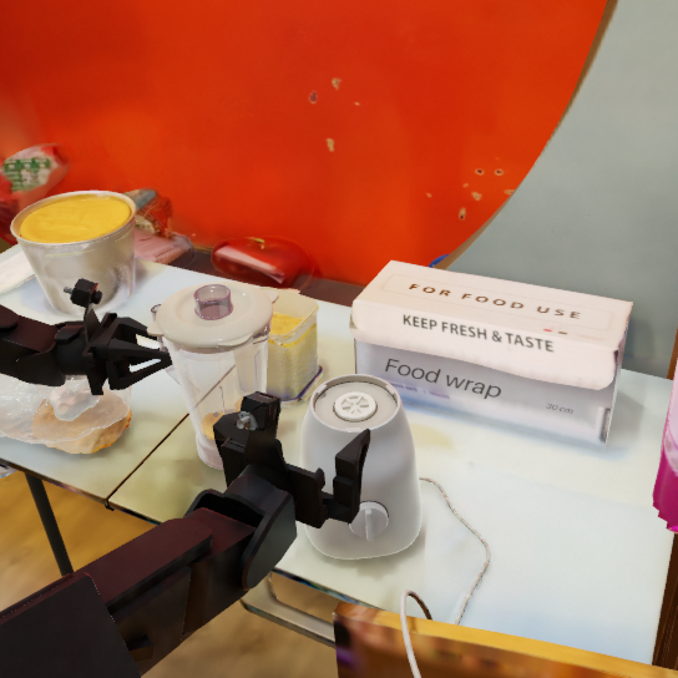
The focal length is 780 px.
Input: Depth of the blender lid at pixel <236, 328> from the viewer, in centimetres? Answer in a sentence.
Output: The blender lid at pixel <236, 328> is at a depth of 87.7 centimeters.
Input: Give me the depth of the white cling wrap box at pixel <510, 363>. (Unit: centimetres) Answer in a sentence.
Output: The camera is separated from the white cling wrap box at pixel <510, 363> by 97.2 centimeters.
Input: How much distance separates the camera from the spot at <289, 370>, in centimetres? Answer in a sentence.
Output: From where the picture was taken, the spot at <289, 370> is about 108.3 centimeters away.
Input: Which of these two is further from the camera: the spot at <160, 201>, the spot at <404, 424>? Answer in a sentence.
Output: In this photo, of the spot at <160, 201> and the spot at <404, 424>, the more distant one is the spot at <160, 201>.
